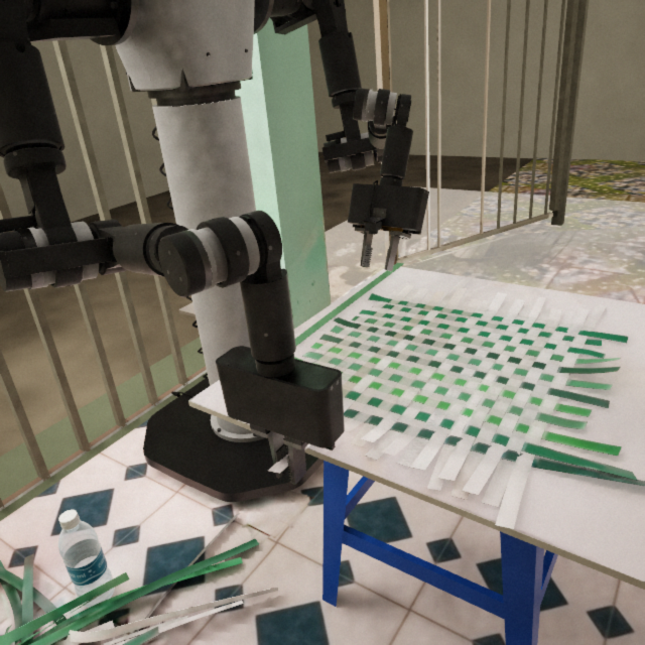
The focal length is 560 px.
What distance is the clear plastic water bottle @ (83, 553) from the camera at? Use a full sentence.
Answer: The distance from the camera to the clear plastic water bottle @ (83, 553) is 3.3 feet.
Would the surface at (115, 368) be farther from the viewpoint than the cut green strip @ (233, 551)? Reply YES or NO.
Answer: YES
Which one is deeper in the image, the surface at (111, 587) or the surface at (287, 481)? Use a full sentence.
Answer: From the camera's viewpoint, the farther of the surface at (287, 481) and the surface at (111, 587) is the surface at (287, 481).
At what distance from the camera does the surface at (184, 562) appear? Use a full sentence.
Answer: The surface at (184, 562) appears at a camera distance of 3.8 feet.
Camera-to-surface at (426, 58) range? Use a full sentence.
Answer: The surface at (426, 58) has a depth from the camera of 8.0 feet.
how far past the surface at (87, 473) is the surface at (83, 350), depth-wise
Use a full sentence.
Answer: Subtracting the depth of the surface at (87, 473) from that of the surface at (83, 350) gives 3.1 feet.
